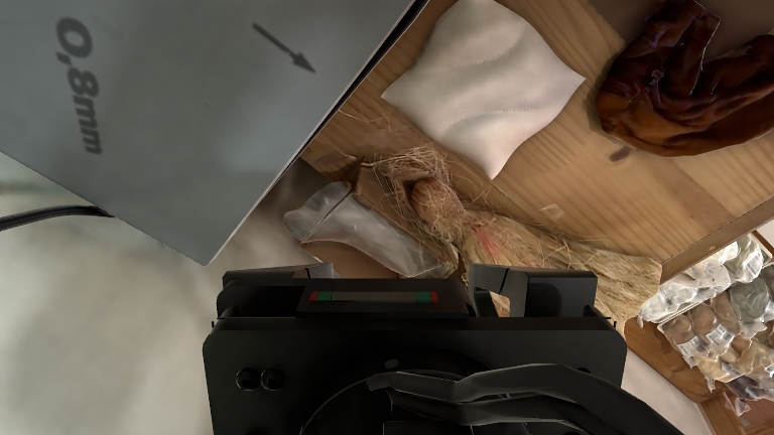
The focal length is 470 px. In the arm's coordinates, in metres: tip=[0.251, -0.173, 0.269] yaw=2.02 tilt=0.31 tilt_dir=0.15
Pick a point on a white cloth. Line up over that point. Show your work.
White cloth: at (475, 45)
Where the gripper would land: (421, 83)
Offset right in the image ≈ 0.046 m
Offset up in the image ≈ 0.036 m
Image right, in the arm's axes = (cos(yaw), sin(yaw)) = (cos(2.02), sin(2.02)) = (-0.434, 0.901)
Image up, in the arm's axes = (-sin(yaw), cos(yaw)) = (-0.901, -0.434)
Move = offset right * image right + offset up * image up = 0.046 * (-0.434, 0.901) + 0.036 * (-0.901, -0.434) = (-0.052, 0.026) m
Target = tip + move = (0.251, -0.173) + (-0.052, 0.026) = (0.199, -0.147) m
Distance to move = sqrt((-0.052)^2 + 0.026^2) = 0.058 m
Already lined up (within 0.02 m)? 0.058 >= 0.02, so no
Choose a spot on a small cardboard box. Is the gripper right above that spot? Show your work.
Small cardboard box: at (386, 188)
Where the gripper would land: (421, 83)
Offset right in the image ≈ -0.029 m
Offset up in the image ≈ -0.100 m
Image right, in the arm's axes = (cos(yaw), sin(yaw)) = (cos(2.02), sin(2.02)) = (-0.434, 0.901)
Image up, in the arm's axes = (-sin(yaw), cos(yaw)) = (-0.901, -0.434)
Move = offset right * image right + offset up * image up = -0.029 * (-0.434, 0.901) + (-0.100) * (-0.901, -0.434) = (0.103, 0.017) m
Target = tip + move = (0.251, -0.173) + (0.103, 0.017) = (0.354, -0.156) m
Distance to move = sqrt(0.103^2 + 0.017^2) = 0.104 m
Lined up (within 0.02 m)? 0.104 >= 0.02, so no
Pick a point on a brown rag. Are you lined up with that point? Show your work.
Brown rag: at (696, 108)
Where the gripper would land: (421, 83)
Offset right in the image ≈ 0.241 m
Offset up in the image ≈ -0.006 m
Image right, in the arm's axes = (cos(yaw), sin(yaw)) = (cos(2.02), sin(2.02)) = (-0.434, 0.901)
Image up, in the arm's axes = (-sin(yaw), cos(yaw)) = (-0.901, -0.434)
Move = offset right * image right + offset up * image up = 0.241 * (-0.434, 0.901) + (-0.006) * (-0.901, -0.434) = (-0.099, 0.220) m
Target = tip + move = (0.251, -0.173) + (-0.099, 0.220) = (0.152, 0.047) m
Distance to move = sqrt((-0.099)^2 + 0.220^2) = 0.241 m
Lined up (within 0.02 m)? 0.241 >= 0.02, so no
